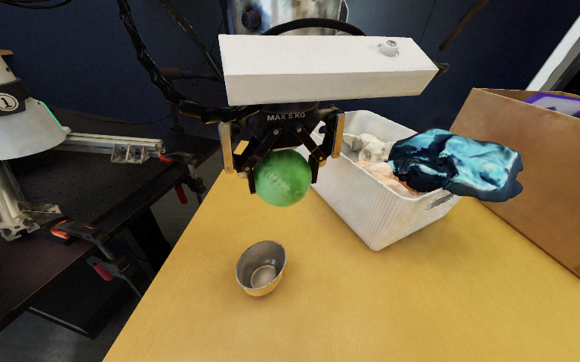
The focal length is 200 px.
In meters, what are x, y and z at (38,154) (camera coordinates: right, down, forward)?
(-0.676, -0.072, 0.549)

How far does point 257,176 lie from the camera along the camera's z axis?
0.850 ft

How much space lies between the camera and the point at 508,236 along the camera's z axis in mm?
502

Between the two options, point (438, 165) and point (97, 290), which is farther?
point (97, 290)

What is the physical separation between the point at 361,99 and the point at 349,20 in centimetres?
63.4

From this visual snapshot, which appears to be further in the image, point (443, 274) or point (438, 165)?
point (443, 274)

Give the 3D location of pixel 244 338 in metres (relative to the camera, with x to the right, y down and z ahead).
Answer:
(-0.068, 0.233, 0.302)

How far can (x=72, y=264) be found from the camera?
1.116 ft

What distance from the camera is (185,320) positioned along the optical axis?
1.030 feet

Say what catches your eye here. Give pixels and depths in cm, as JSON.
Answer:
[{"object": "blue cloth", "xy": [498, 167], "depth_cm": 33.4}, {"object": "metal container", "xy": [260, 259], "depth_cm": 39.1}]

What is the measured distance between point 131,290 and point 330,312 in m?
1.088

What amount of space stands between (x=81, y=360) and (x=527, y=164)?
160.7 cm

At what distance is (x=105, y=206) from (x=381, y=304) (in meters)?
0.570

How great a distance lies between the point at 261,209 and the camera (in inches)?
20.17

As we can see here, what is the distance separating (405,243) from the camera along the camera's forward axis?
46.2 centimetres

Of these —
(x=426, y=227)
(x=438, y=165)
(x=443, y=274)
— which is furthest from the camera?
(x=426, y=227)

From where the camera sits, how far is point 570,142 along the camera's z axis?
0.418 metres

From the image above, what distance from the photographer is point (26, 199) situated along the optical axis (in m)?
0.416
